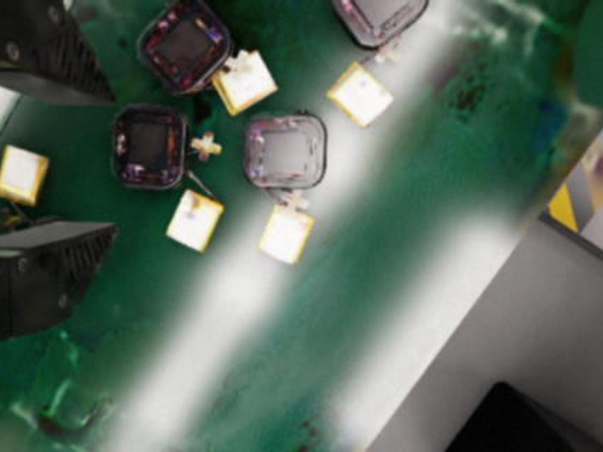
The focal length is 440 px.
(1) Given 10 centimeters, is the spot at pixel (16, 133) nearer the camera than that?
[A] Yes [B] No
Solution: [B] No
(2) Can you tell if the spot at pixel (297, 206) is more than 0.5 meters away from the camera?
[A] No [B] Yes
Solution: [A] No
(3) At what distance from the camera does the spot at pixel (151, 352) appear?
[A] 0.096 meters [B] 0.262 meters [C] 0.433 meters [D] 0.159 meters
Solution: [B] 0.262 meters
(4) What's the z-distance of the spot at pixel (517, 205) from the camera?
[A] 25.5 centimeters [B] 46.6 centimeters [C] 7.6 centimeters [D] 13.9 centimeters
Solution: [A] 25.5 centimeters
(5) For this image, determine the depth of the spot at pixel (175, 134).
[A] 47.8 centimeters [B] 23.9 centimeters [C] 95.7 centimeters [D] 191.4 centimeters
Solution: [B] 23.9 centimeters
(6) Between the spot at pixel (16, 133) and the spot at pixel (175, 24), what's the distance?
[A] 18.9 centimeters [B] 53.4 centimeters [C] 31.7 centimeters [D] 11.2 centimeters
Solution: [D] 11.2 centimeters
